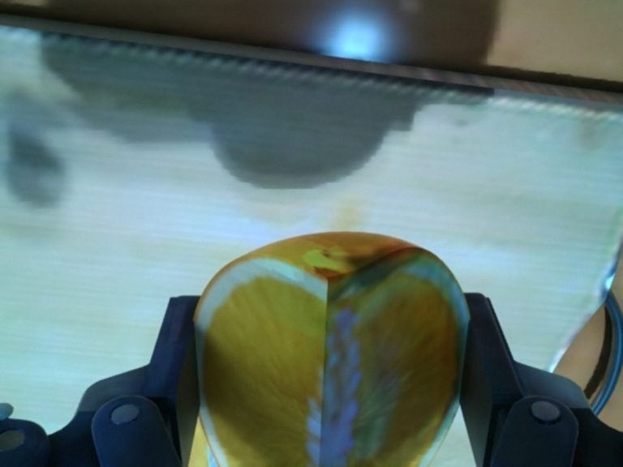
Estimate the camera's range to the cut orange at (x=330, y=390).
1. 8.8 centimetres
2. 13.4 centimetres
2

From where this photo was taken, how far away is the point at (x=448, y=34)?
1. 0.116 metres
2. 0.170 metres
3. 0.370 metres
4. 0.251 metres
4

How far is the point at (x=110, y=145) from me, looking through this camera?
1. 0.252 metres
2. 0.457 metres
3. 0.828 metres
1

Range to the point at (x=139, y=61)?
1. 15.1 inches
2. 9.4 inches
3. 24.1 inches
2

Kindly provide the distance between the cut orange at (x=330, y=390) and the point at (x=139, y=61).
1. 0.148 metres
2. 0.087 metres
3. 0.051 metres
1

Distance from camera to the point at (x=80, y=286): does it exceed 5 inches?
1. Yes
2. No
1

